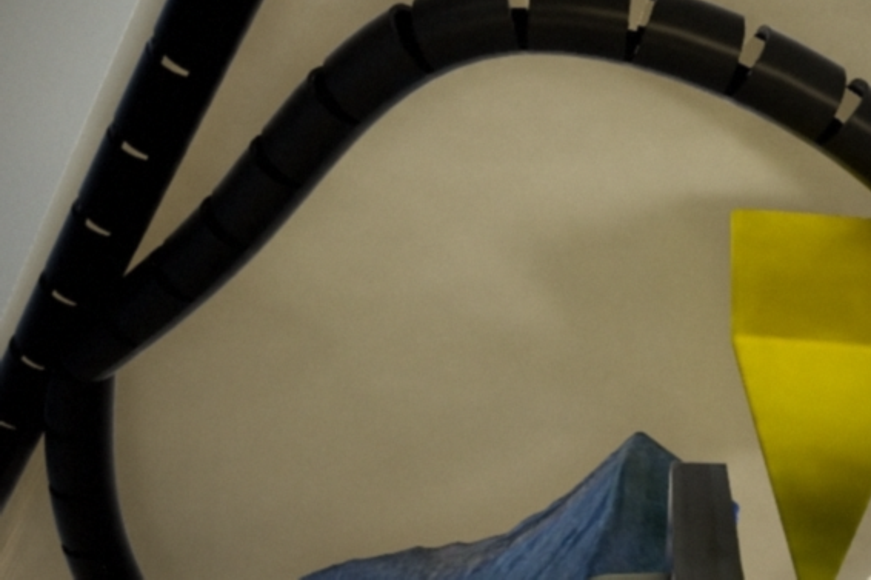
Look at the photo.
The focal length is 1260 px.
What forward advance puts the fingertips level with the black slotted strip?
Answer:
10 mm
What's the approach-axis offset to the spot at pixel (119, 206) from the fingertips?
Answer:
16 mm
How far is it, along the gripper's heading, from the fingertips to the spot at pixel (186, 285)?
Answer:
19 mm
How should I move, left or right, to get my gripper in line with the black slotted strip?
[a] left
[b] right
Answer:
a
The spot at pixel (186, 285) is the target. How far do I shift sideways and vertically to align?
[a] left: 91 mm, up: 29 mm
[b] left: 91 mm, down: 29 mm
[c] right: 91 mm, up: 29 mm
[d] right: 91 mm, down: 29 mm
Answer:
a
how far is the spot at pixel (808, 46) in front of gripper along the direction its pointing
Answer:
7 mm
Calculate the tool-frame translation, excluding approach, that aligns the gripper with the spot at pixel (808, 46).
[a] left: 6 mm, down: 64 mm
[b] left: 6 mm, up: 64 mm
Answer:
b
